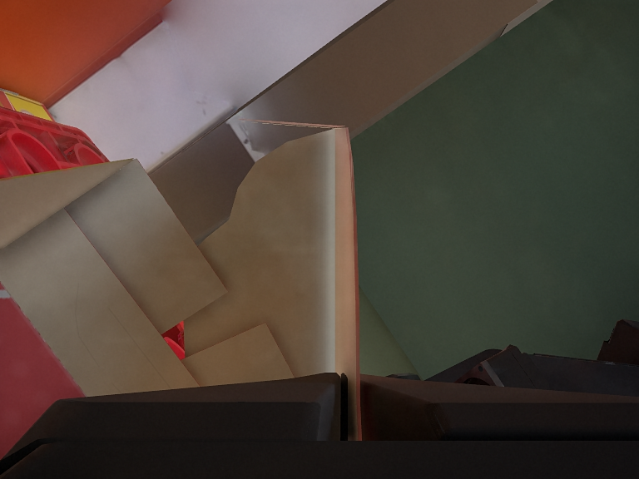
Need depth of the spot at pixel column 3, row 273 from the camera. Give it in inches.

Roughly 8.2 inches.

What's the z-distance of the spot at pixel column 257, row 267 from the camera, in inches?

Roughly 8.3 inches.

Find how much deeper the spot at pixel column 621, row 389 is than the spot at pixel column 63, row 282 in this image. Give it in inches.

Roughly 7.8 inches.

The spot at pixel column 96, row 347 is how far from the camera, in inches?

Roughly 8.4 inches.

